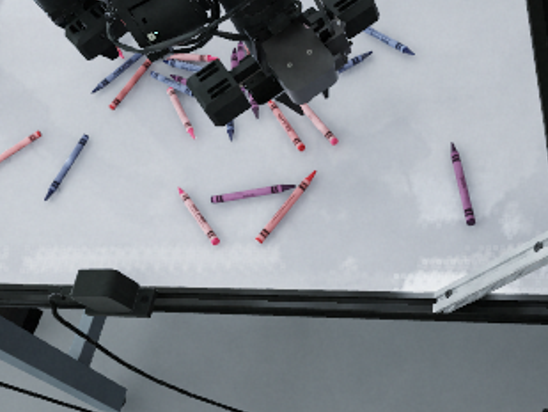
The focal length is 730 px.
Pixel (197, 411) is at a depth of 153.3 centimetres.
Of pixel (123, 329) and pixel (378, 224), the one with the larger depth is pixel (123, 329).
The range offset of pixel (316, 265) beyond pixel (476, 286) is 12.1 centimetres.
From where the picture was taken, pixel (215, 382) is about 155.1 centimetres away.
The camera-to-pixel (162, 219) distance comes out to 78.8 centimetres.
